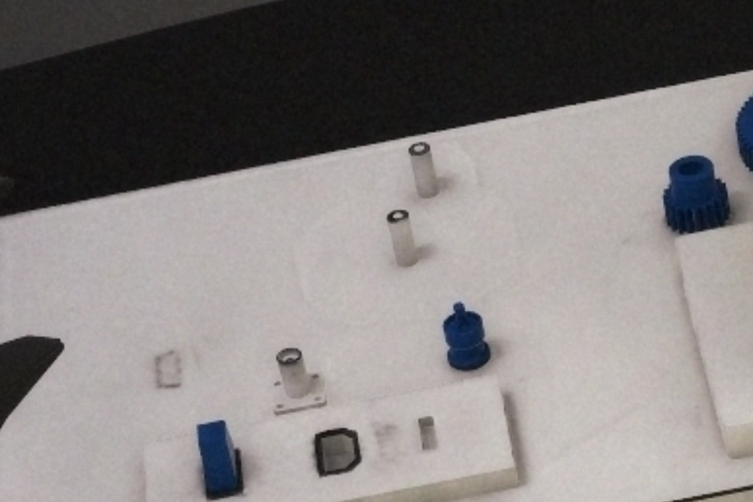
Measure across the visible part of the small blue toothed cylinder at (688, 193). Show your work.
True size ≈ 2.1 cm
Endpoints: (663, 198), (725, 188)
Size in the image = √((725 − 663)² + (198 − 188)²) = 63 px
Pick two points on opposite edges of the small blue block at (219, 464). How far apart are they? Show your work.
True size ≈ 2.2 cm
Endpoints: (211, 422), (225, 492)
Size in the image = √((225 − 211)² + (492 − 422)²) = 71 px
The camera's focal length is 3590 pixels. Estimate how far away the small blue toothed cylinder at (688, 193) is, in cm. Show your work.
Depth = focal length × true size ÷ size in the image = 3590 × 2.1 ÷ 63 = 119.7 cm
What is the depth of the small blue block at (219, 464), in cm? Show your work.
Depth = focal length × true size ÷ size in the image = 3590 × 2.2 ÷ 71 = 111.2 cm
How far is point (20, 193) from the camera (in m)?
1.300
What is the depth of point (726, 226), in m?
1.189
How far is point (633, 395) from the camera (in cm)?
114.7
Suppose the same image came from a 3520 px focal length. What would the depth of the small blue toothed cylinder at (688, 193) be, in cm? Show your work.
Depth = focal length × true size ÷ size in the image = 3520 × 2.1 ÷ 63 = 117.3 cm
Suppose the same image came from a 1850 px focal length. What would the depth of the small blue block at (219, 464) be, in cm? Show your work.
Depth = focal length × true size ÷ size in the image = 1850 × 2.2 ÷ 71 = 57.3 cm
